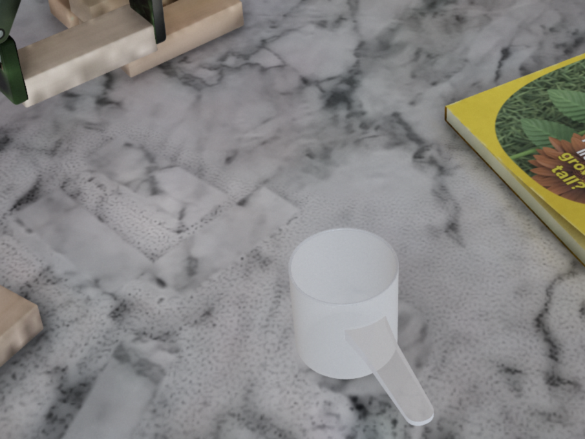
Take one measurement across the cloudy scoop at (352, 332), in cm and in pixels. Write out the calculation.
Actual size ≈ 4.6 cm
Endpoints: (296, 346), (398, 321)
Apparent size = √((398 - 296)² + (346 - 321)²) = 105 px
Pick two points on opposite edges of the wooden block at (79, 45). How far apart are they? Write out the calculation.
Actual size ≈ 2.9 cm
Endpoints: (71, 27), (93, 78)
Apparent size = √((93 - 71)² + (78 - 27)²) = 56 px
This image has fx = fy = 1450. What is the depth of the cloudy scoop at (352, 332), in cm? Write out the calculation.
Depth = focal length · actual size / apparent size = 1450 · 4.6 / 105 = 63.5 cm
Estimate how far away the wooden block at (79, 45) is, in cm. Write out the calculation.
Depth = focal length · actual size / apparent size = 1450 · 2.9 / 56 = 75.1 cm
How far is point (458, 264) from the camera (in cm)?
67.4
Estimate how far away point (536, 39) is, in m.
0.792
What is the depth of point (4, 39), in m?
0.663
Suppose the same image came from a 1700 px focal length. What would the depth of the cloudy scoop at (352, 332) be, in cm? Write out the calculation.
Depth = focal length · actual size / apparent size = 1700 · 4.6 / 105 = 74.5 cm
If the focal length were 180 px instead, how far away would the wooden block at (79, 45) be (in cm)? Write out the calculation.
Depth = focal length · actual size / apparent size = 180 · 2.9 / 56 = 9.3 cm
